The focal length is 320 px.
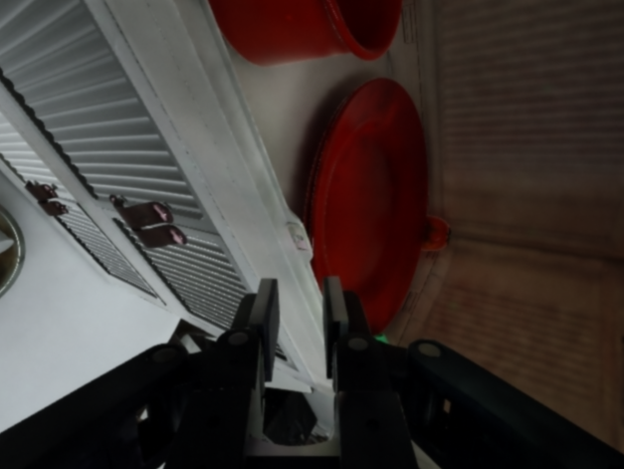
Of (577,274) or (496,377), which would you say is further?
(577,274)

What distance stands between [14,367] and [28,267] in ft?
0.590

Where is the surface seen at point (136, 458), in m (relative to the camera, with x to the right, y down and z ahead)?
(-0.039, 0.050, 0.071)

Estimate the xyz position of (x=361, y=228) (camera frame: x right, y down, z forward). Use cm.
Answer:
(5.4, -0.7, 34.3)

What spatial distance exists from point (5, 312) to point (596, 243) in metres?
0.881

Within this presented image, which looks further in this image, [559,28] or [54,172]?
[54,172]

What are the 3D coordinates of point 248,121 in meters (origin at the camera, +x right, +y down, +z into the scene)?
(-0.032, -0.056, 0.158)

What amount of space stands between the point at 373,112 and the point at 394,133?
0.209 feet

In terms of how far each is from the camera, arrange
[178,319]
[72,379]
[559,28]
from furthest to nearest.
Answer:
[178,319] → [72,379] → [559,28]

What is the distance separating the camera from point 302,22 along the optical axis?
152 mm

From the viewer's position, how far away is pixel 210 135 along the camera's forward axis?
0.530ft

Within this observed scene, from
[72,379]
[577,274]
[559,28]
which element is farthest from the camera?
[72,379]

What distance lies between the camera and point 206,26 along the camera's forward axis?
13.3cm

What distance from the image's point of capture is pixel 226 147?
0.528ft

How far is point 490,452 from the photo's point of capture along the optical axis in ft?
0.210

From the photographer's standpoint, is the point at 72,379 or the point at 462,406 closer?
the point at 462,406

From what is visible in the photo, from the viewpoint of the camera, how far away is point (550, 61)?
29.6cm

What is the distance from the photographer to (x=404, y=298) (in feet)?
1.308

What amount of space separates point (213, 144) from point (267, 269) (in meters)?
0.095

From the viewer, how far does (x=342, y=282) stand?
1.061 feet

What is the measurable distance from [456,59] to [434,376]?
1.193 feet

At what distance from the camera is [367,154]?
1.095 ft

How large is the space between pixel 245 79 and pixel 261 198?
0.287 feet
